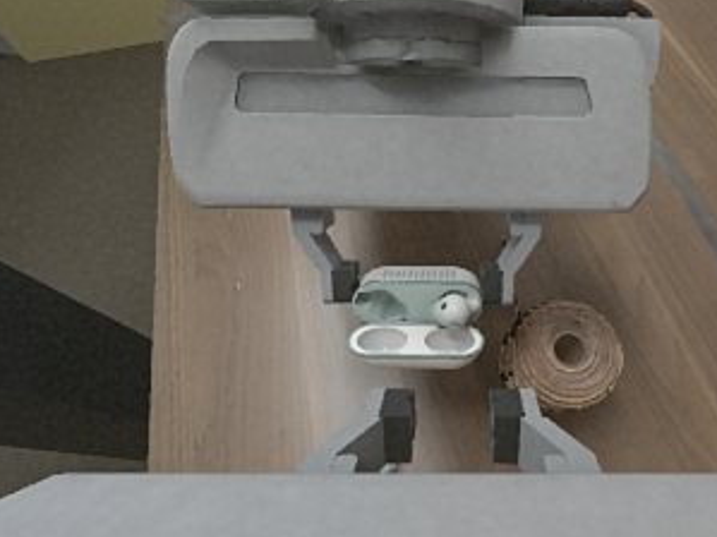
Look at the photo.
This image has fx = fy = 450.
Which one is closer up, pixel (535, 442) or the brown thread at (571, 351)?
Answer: pixel (535, 442)
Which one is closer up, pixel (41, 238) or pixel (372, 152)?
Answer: pixel (372, 152)
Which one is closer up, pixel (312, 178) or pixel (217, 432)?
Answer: pixel (312, 178)
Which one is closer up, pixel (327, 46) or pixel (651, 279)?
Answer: pixel (327, 46)
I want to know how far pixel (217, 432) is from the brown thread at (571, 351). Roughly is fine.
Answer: 25cm
